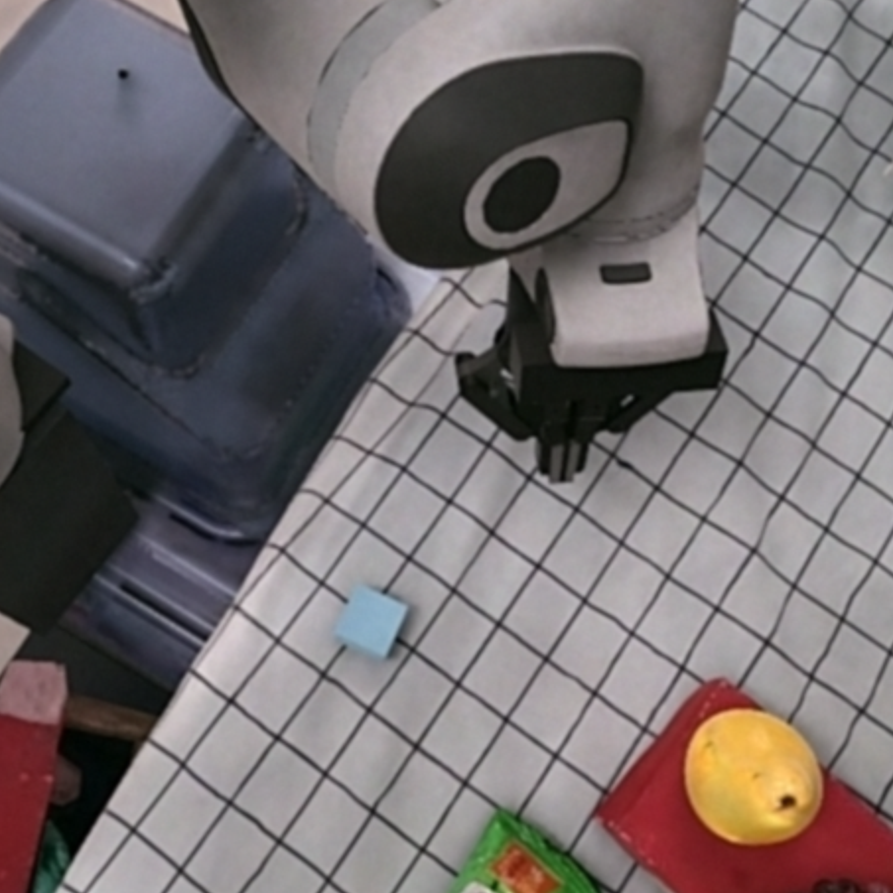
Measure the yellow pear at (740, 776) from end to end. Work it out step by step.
Real span ≈ 7.5 cm
Endpoints: (686, 776), (822, 776)
Span in pixels = 822 - 686 = 136 px
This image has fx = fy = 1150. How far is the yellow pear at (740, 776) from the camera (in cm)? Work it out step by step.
Distance = focal length × real span / span in pixels = 1150 × 7.5 / 136 = 63.4 cm
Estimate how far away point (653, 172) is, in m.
0.47
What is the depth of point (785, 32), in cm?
92.8
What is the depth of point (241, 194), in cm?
84.7
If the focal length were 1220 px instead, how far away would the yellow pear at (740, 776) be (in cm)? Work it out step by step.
Distance = focal length × real span / span in pixels = 1220 × 7.5 / 136 = 67.3 cm
